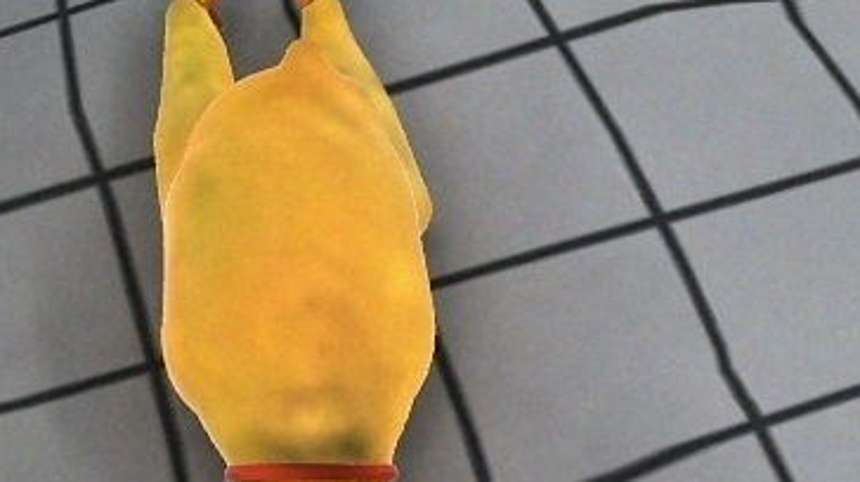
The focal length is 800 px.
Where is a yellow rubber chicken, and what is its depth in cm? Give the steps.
Location: (322, 386)
Edges: (168, 371), (429, 361)
Size in pixels = √((429 − 168)² + (371 − 361)²) = 261 px
Physical size ≈ 3.8 cm
Distance = focal length × physical size / size in pixels = 800 × 3.8 / 261 = 11.6 cm
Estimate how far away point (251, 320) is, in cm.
10.8
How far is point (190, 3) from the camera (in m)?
0.147
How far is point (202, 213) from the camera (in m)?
0.114
